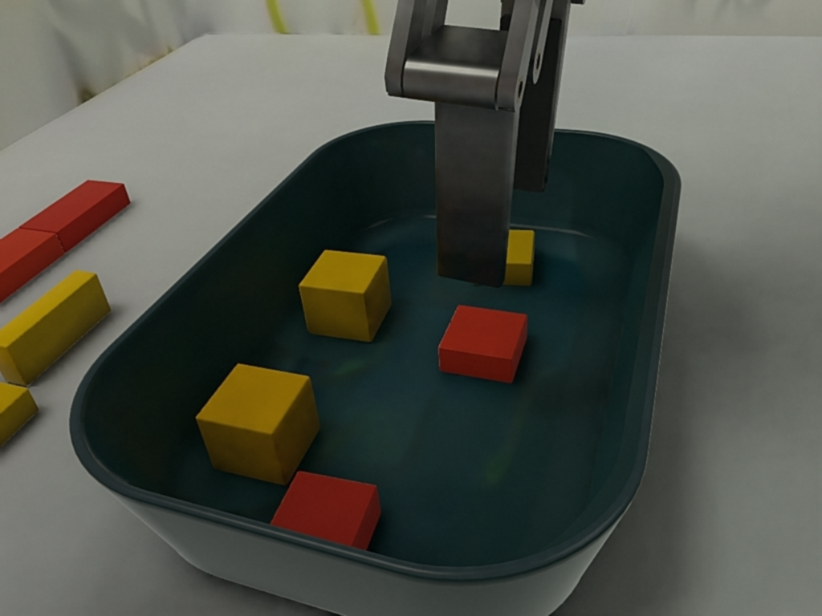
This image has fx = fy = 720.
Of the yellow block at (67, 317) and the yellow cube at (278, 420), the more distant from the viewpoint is the yellow block.
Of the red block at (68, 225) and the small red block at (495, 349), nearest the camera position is the small red block.
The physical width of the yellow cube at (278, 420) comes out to 0.042 m.
